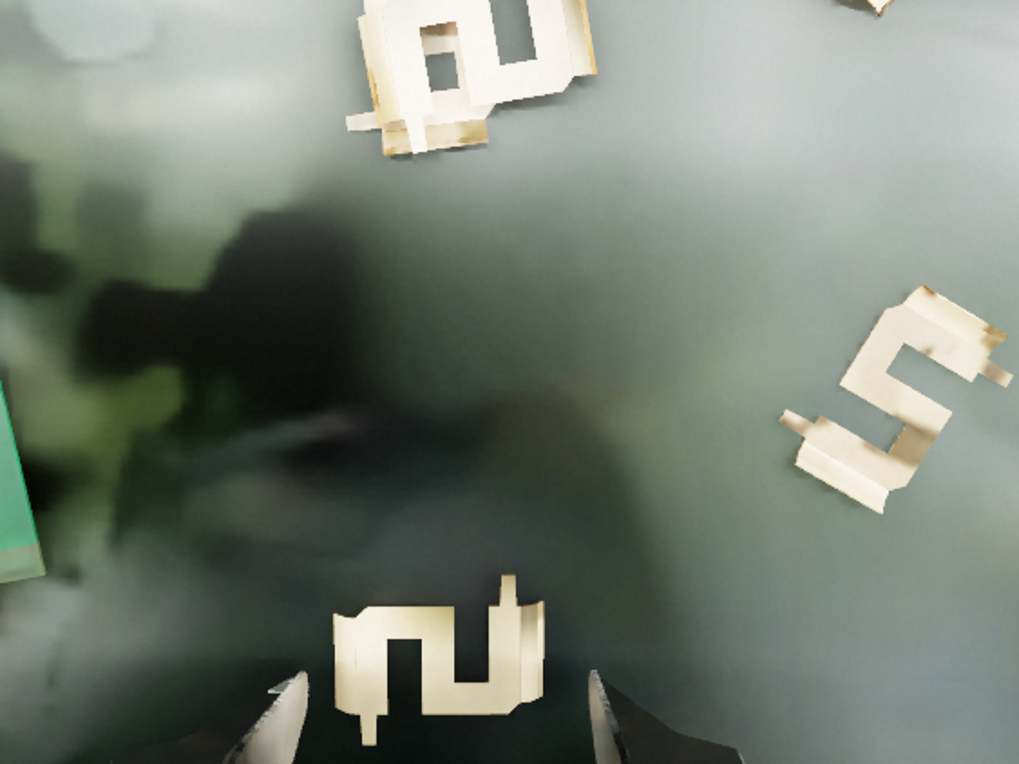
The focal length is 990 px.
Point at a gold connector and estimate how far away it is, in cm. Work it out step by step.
Location: (513, 647)
Edges: (429, 606), (452, 713)
Span in pixels = sqrt((452 - 429)^2 + (713 - 606)^2) = 109 px
Real span: about 1.5 cm
Distance from the camera = focal length * real span / span in pixels = 990 * 1.5 / 109 = 13.6 cm
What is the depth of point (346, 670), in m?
0.136
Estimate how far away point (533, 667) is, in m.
0.136
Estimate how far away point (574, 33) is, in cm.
12.5
